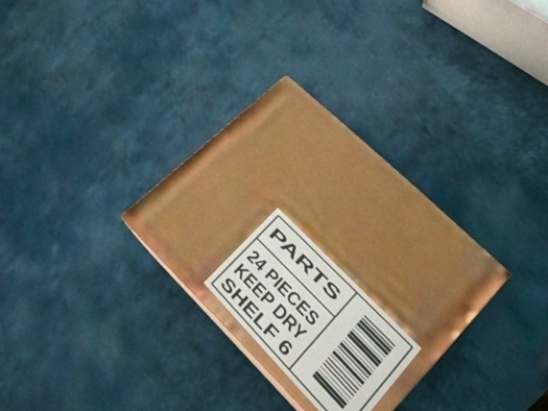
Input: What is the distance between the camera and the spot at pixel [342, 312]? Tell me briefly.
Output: The spot at pixel [342, 312] lies at roughly 0.224 meters from the camera.
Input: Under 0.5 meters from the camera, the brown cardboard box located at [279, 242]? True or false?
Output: true
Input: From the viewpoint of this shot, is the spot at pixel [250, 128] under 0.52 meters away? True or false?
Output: true
